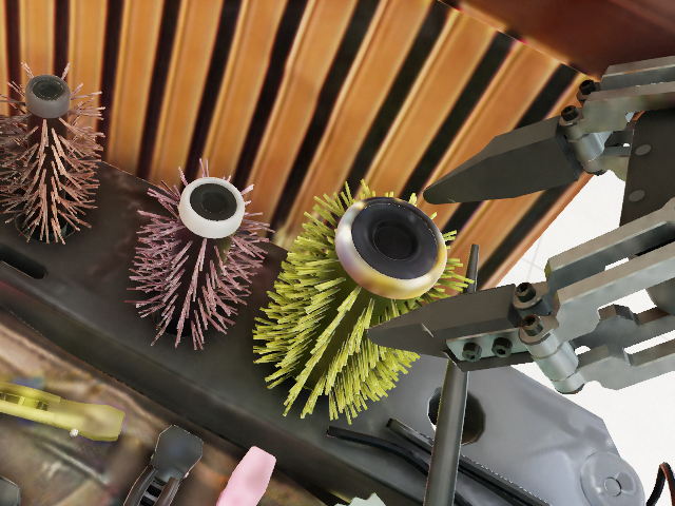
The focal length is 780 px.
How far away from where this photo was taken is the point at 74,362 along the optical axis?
334mm

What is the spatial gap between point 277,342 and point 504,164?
113mm

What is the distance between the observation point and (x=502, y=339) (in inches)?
8.61

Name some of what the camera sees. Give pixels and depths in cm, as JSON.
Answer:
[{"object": "yellow hair clip", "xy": [22, 404], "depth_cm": 32.4}, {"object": "large green round brush", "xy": [364, 284], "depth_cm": 26.6}, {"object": "dark grey sectioning clip", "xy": [170, 463], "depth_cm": 32.2}]

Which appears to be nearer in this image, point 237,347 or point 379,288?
point 379,288

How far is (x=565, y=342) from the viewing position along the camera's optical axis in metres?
0.203

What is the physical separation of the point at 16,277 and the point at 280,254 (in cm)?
11.8

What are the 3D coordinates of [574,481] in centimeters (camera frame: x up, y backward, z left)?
(-10.4, -35.5, -10.8)

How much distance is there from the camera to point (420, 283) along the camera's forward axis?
266 millimetres

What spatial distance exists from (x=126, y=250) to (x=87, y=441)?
0.084 m

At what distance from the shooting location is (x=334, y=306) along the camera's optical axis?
28.5 cm

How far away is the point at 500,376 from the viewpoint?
0.375m

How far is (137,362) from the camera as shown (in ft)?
1.090

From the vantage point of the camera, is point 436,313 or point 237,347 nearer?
point 436,313

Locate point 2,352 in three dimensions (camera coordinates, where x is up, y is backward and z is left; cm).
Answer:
(-4.2, -33.1, 14.2)

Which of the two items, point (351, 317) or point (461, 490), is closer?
point (351, 317)

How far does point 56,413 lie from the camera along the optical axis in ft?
1.062

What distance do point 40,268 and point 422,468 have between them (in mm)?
184
